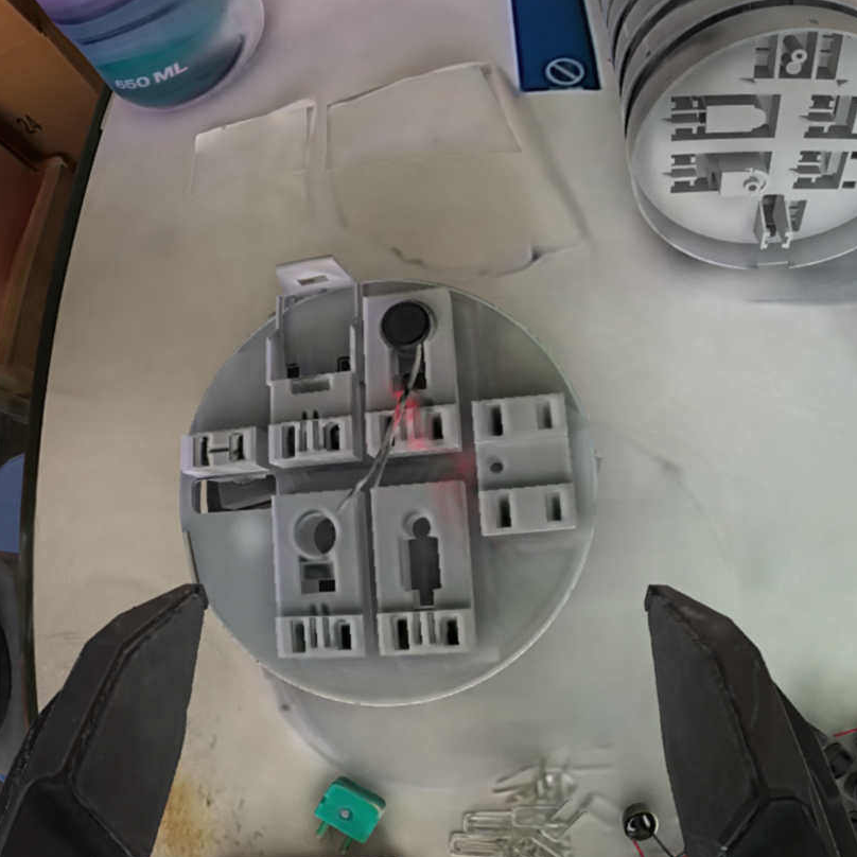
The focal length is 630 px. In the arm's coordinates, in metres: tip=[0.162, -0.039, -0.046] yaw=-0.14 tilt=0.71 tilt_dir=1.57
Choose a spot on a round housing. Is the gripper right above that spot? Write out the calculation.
Round housing: pixel (502, 535)
Spot straight below the gripper: (438, 591)
Gap right in the image ≈ 0.013 m
Gap up in the image ≈ 0.013 m
Image right, in the arm's axes = (cos(yaw), sin(yaw)) = (cos(-0.14), sin(-0.14)) = (0.990, -0.140)
Image up, in the arm's axes = (-sin(yaw), cos(yaw)) = (0.140, 0.990)
Move = gap right * image right + gap up * image up = 0.013 * (0.990, -0.140) + 0.013 * (0.140, 0.990) = (0.015, 0.011) m
Target = tip + move = (0.162, -0.039) + (0.015, 0.011) = (0.177, -0.028) m
Length of the move = sqrt(0.015^2 + 0.011^2) = 0.019 m
Lined up (within 0.02 m)? 0.019 < 0.02, so yes
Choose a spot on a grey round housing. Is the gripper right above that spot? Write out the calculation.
Grey round housing: pixel (709, 97)
Spot straight below the gripper: (438, 591)
Gap right in the image ≈ 0.080 m
Gap up in the image ≈ 0.141 m
Image right, in the arm's axes = (cos(yaw), sin(yaw)) = (cos(-0.14), sin(-0.14)) = (0.990, -0.140)
Image up, in the arm's axes = (-sin(yaw), cos(yaw)) = (0.140, 0.990)
Move = gap right * image right + gap up * image up = 0.080 * (0.990, -0.140) + 0.141 * (0.140, 0.990) = (0.099, 0.128) m
Target = tip + move = (0.162, -0.039) + (0.099, 0.128) = (0.261, 0.089) m
Length of the move = sqrt(0.099^2 + 0.128^2) = 0.162 m
Lined up (within 0.02 m)? 0.162 >= 0.02, so no
